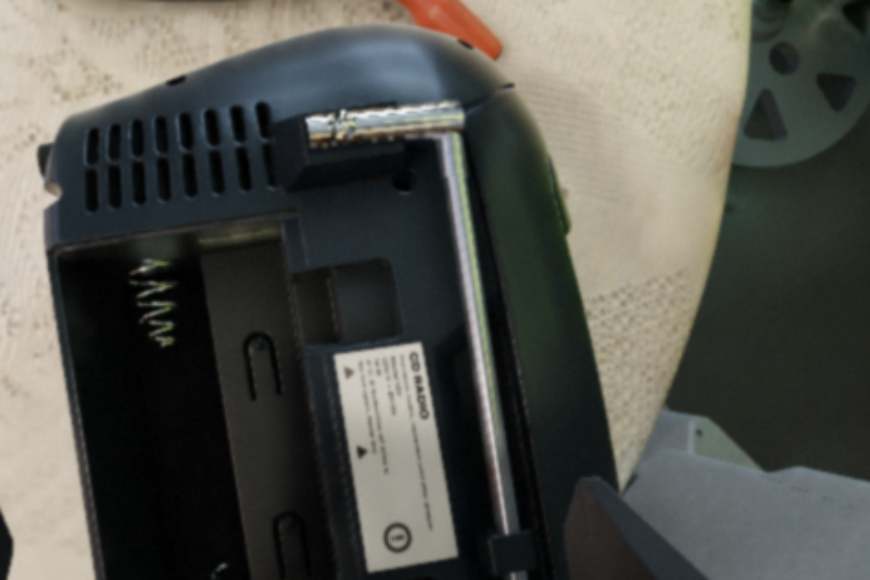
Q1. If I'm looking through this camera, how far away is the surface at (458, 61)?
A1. 7.3 in

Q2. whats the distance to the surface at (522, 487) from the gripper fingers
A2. 2.7 in

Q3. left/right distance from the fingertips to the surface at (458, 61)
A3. right 1.6 in

